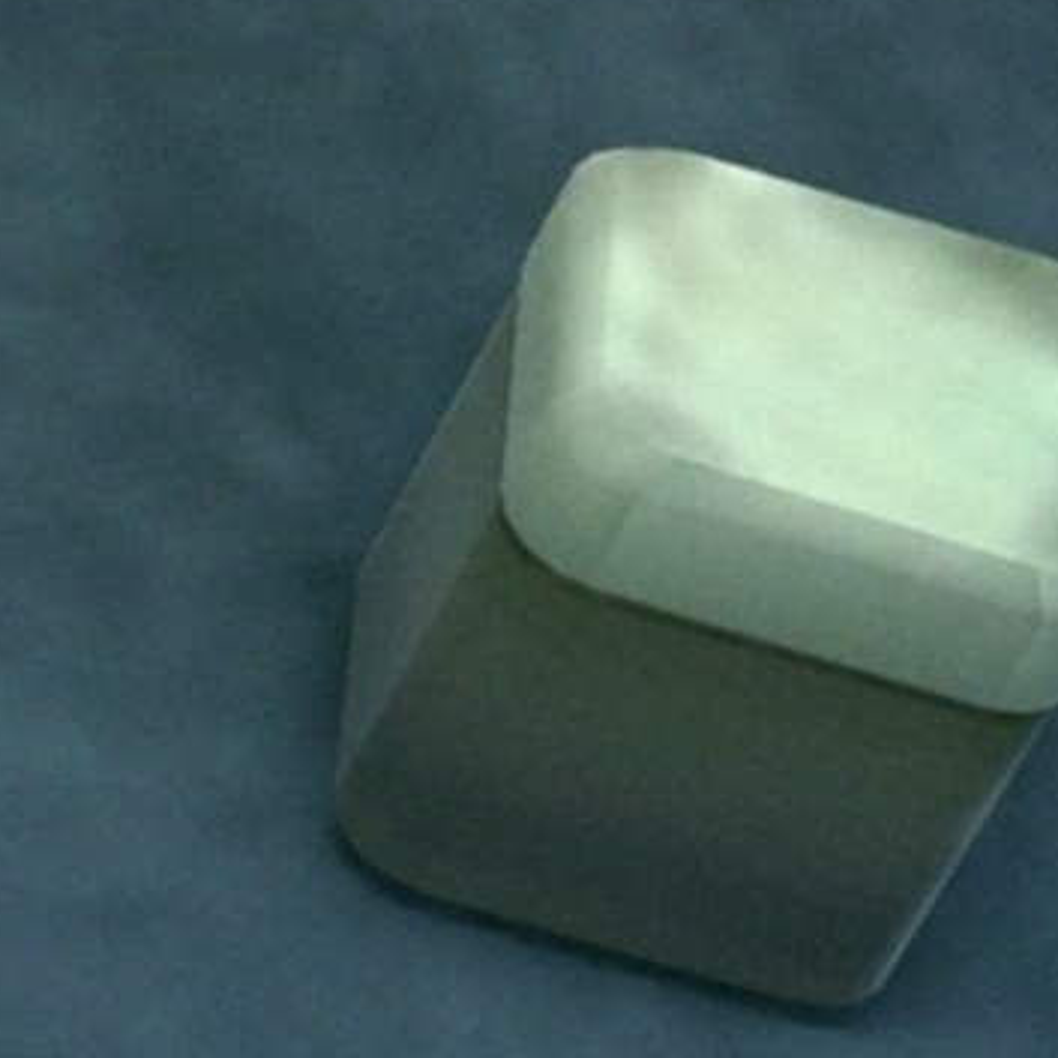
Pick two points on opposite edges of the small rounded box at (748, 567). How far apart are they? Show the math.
Physical size: about 3.9 cm
Edge pixels: (634, 955), (856, 201)
Size in pixels = sqrt((856 - 634)^2 + (955 - 201)^2) = 786 px
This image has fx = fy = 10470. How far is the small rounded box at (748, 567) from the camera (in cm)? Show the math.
Distance = focal length * physical size / size in pixels = 10470 * 3.9 / 786 = 52.0 cm
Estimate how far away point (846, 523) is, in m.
0.505
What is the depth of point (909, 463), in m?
0.510
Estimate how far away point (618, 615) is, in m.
0.508
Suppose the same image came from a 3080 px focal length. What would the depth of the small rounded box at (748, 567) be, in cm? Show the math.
Distance = focal length * physical size / size in pixels = 3080 * 3.9 / 786 = 15.3 cm
